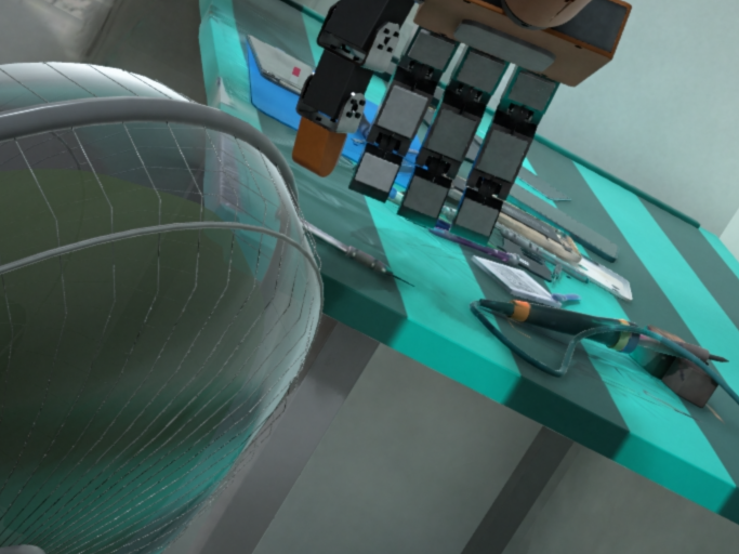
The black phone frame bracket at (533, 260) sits 1.60 metres from the camera.
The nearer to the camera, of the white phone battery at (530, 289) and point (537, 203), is the white phone battery at (530, 289).
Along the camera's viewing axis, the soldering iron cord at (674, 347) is 1.43 metres out.
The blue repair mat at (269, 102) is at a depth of 1.60 metres.
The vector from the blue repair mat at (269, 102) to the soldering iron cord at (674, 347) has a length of 0.42 metres.
